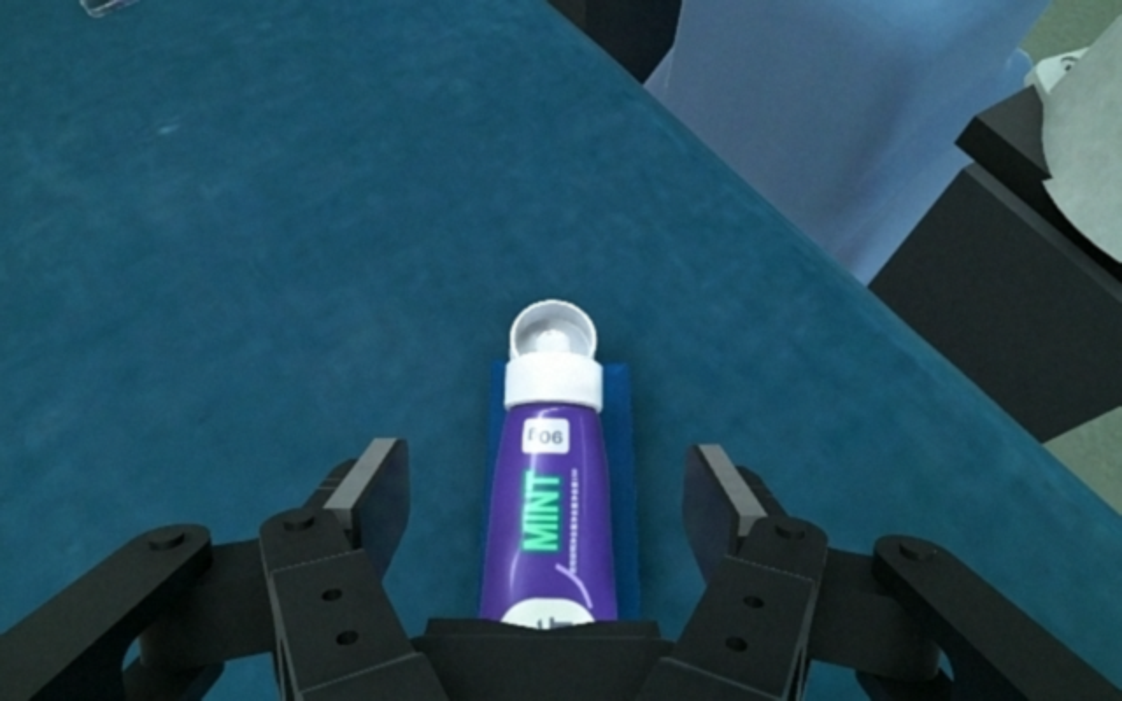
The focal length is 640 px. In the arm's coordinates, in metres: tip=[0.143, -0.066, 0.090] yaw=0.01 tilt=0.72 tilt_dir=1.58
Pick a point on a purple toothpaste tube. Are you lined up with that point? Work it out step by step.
Purple toothpaste tube: pixel (537, 454)
Spot straight below the gripper: (546, 520)
Offset right in the image ≈ -0.003 m
Offset up in the image ≈ 0.019 m
Image right, in the arm's axes = (cos(yaw), sin(yaw)) = (cos(0.01), sin(0.01)) = (1.000, 0.010)
Image up, in the arm's axes = (-sin(yaw), cos(yaw)) = (-0.010, 1.000)
Move = offset right · image right + offset up · image up = -0.003 · (1.000, 0.010) + 0.019 · (-0.010, 1.000) = (-0.003, 0.019) m
Goal = tip + move = (0.143, -0.066) + (-0.003, 0.019) = (0.140, -0.047) m
Length of the move = √((-0.003)² + 0.019²) = 0.019 m
Lined up (within 0.02 m)? 0.019 < 0.02, so yes
